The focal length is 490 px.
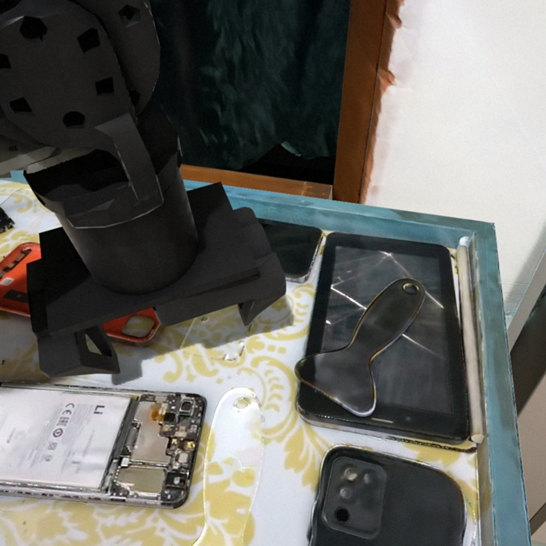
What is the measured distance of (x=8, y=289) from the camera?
413 mm

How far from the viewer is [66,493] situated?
0.281 meters

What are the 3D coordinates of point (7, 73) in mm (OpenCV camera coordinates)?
(-70, -52, 128)

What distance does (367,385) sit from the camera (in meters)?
0.327

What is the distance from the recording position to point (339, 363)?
340mm

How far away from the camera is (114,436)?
0.306 m

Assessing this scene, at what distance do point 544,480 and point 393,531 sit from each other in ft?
1.612

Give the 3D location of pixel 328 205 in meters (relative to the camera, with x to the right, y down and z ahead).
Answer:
(0.053, -0.065, 0.468)

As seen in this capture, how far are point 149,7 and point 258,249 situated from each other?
136mm

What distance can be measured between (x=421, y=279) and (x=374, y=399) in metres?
0.132

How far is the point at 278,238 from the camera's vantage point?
0.454m

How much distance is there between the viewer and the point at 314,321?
373 mm

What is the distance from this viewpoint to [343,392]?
32.3cm

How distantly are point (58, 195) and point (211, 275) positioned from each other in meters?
0.081

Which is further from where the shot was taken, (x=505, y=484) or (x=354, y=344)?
(x=354, y=344)

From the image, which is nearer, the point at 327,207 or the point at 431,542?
the point at 431,542

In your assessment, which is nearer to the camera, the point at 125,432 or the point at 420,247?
the point at 125,432
